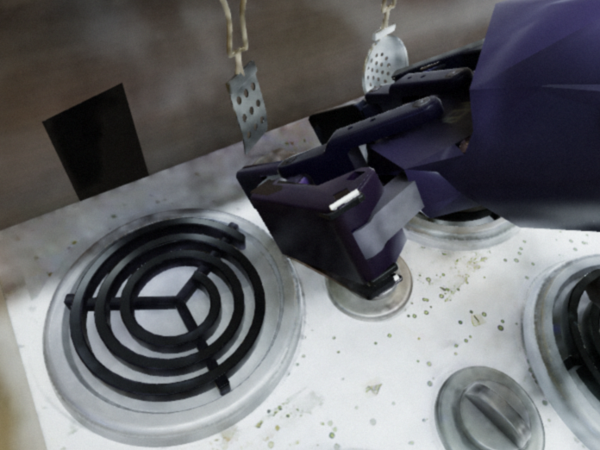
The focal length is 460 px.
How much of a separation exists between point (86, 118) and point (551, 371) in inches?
11.32

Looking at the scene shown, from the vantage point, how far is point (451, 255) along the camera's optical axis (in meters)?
0.292

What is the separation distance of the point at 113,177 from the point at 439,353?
22.8 centimetres

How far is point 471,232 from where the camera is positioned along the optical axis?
11.42 inches

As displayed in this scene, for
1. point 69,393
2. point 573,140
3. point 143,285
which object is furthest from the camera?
point 143,285

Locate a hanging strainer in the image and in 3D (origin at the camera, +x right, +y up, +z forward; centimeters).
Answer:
(396,48), at (6.1, 11.3, 28.6)

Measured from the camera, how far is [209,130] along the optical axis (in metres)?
0.324

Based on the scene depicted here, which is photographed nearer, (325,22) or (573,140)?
(573,140)

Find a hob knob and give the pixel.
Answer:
(506, 432)

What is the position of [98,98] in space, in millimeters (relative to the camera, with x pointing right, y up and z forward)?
(-113, 71, 262)

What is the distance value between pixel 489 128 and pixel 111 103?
0.732 ft

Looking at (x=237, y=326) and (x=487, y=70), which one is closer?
(x=487, y=70)

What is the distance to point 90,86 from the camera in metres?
0.255

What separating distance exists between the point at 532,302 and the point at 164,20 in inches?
10.32

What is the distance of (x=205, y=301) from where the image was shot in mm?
261

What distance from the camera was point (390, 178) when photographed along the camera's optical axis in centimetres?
16.1

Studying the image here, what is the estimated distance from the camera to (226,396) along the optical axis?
0.225 meters

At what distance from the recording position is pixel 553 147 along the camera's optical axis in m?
0.107

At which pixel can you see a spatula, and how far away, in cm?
(241, 76), 22.9 cm

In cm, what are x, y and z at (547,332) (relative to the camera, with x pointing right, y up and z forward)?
(13.5, -5.8, 24.9)
